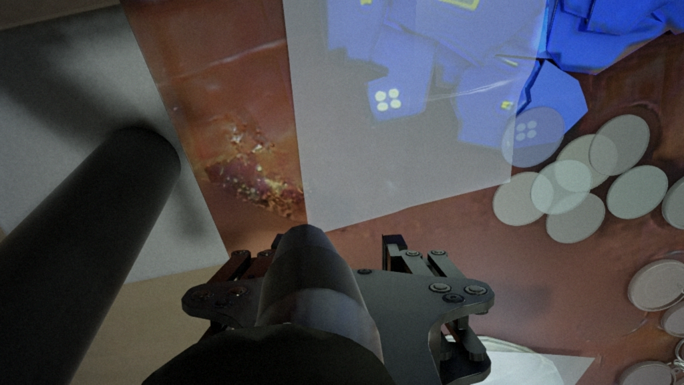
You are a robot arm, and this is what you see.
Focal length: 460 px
Prompt: Distance of the translucent disc at (544, 128) relative to the keychain at (648, 288)?
(a) 23 centimetres (b) 16 centimetres
Response: b

Prompt: I want to know how far the translucent disc at (544, 128) is from the camera.
(a) 25 centimetres (b) 40 centimetres
Response: a

Prompt: Checking: how far is the grey disc at (645, 184) from my camera right now?
(a) 84 centimetres (b) 58 centimetres (c) 40 centimetres (d) 28 centimetres
Response: d

Prompt: does the keychain at (648, 288) exceed 50 centimetres in distance from the camera
(a) Yes (b) No
Response: b

